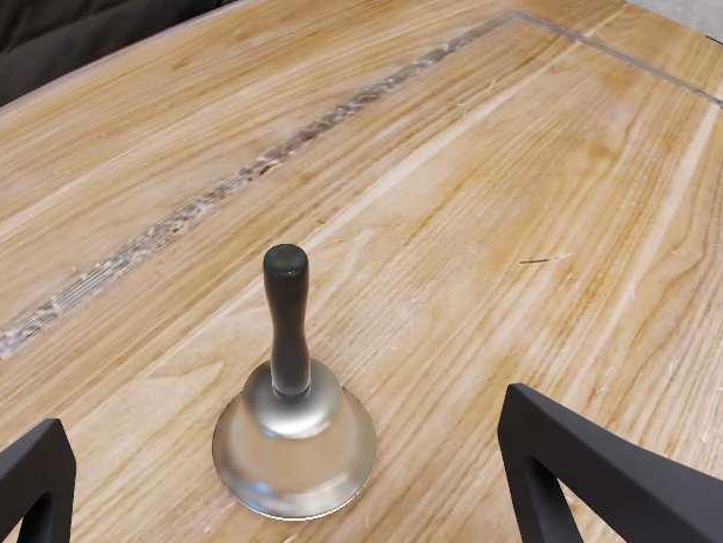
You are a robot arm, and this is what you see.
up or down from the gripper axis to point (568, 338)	down
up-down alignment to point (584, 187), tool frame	down by 0.06 meters
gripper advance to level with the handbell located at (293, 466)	0.08 meters
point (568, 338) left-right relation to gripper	right
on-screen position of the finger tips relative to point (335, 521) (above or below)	above
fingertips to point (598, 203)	0.36 meters
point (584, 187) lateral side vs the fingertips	right
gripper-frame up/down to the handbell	down by 0.10 meters
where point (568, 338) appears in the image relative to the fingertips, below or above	above
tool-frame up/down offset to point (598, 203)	down by 0.07 meters
